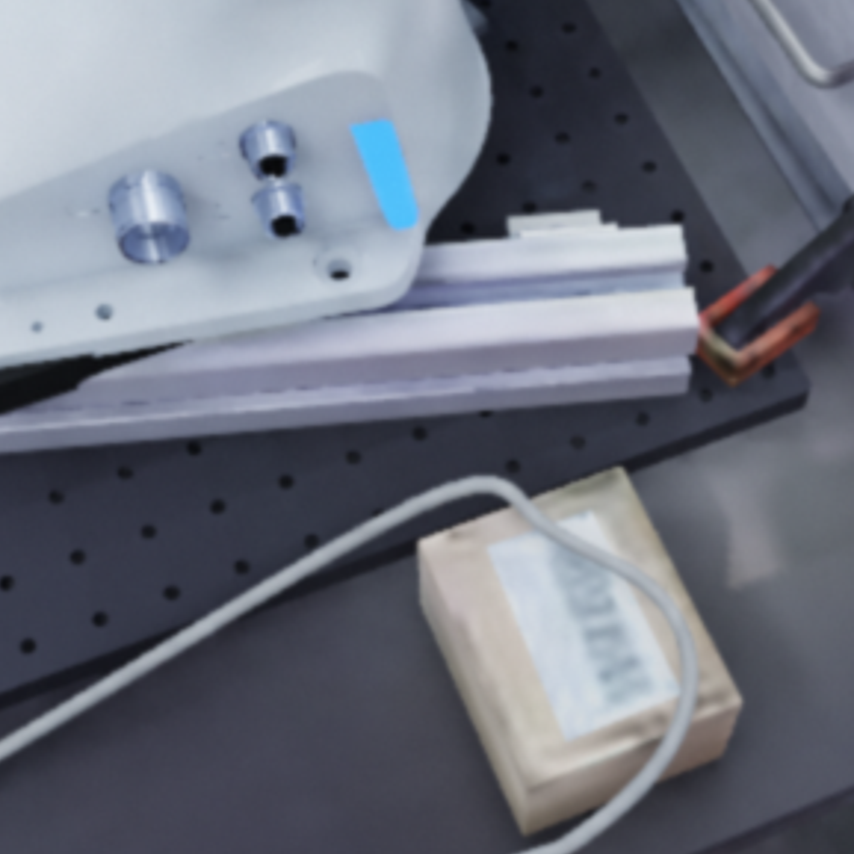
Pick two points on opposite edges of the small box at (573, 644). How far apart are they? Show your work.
Physical size ≈ 7.3 cm
Edge pixels: (461, 694), (658, 607)
Size in the image = √((658 − 461)² + (694 − 607)²) = 215 px
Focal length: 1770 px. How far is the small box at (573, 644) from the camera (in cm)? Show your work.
Distance = focal length × physical size / size in the image = 1770 × 7.3 / 215 = 60.1 cm
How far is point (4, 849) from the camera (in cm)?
57.9
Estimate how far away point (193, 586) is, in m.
0.608
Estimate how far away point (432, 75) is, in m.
0.571
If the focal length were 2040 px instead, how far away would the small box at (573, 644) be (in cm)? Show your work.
Distance = focal length × physical size / size in the image = 2040 × 7.3 / 215 = 69.3 cm
